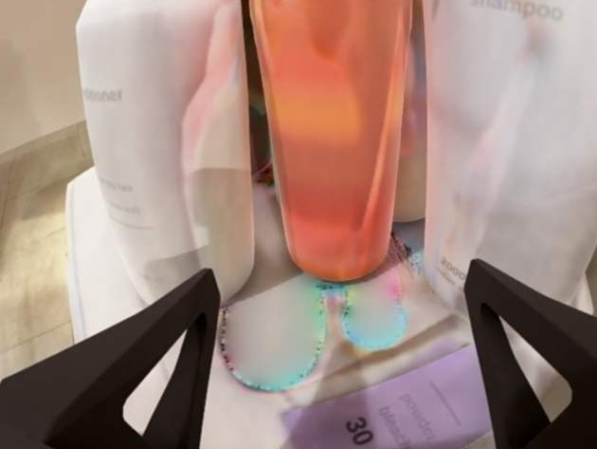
From where this photo was taken, how far away is the orange bottle @ (343, 88)? A rough figure will do. Say it as you would aloud.
five inches
Who's farther from the camera here, the purple sachet @ (449, 420) or the large white pump bottle @ (515, 159)?
the purple sachet
I need the depth offset of pixel (132, 411) relative to pixel (327, 55), please. A rough figure will do. Say it as you would aloud.
one inch
Depth of pixel (340, 104) from the viewer? A rough figure will do. Say it as you would aloud.
six inches
